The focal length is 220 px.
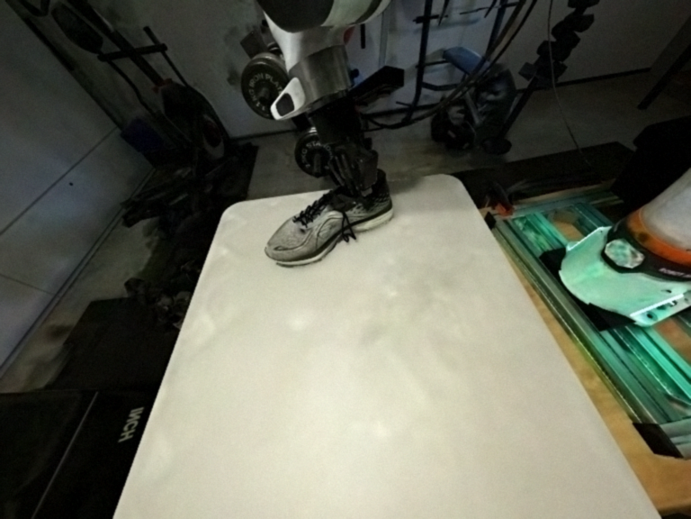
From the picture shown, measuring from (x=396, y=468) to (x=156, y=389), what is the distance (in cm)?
145.2

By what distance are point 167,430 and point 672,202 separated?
2.476ft

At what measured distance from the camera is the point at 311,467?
277mm

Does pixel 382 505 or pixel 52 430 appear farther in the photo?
pixel 52 430

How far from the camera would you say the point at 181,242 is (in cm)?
178.7

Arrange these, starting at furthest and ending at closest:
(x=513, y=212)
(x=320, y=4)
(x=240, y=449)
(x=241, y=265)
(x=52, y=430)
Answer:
(x=52, y=430) > (x=513, y=212) > (x=241, y=265) > (x=240, y=449) > (x=320, y=4)

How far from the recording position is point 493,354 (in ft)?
1.064

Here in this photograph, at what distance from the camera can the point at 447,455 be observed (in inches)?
10.58

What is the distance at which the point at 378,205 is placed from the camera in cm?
44.6

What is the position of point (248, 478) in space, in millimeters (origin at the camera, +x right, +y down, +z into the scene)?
(-120, 271, 278)

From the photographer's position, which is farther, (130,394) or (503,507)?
(130,394)

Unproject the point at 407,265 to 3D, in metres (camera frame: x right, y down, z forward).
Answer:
(0.117, 0.011, 0.427)

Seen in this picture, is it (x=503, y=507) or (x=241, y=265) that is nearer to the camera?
(x=503, y=507)

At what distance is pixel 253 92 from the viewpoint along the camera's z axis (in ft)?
1.894

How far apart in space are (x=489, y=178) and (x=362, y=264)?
1889mm

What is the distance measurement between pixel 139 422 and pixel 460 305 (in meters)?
1.179

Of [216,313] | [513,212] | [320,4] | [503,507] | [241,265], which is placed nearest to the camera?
[320,4]

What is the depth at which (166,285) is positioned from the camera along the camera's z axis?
61.40 inches

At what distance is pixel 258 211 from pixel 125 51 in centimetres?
171.3

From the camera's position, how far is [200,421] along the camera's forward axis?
1.045 feet

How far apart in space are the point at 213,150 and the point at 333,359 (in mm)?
1962

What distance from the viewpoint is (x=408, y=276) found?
41.3 centimetres

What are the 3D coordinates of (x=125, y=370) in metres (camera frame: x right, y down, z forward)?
(-1.226, 0.619, 1.247)
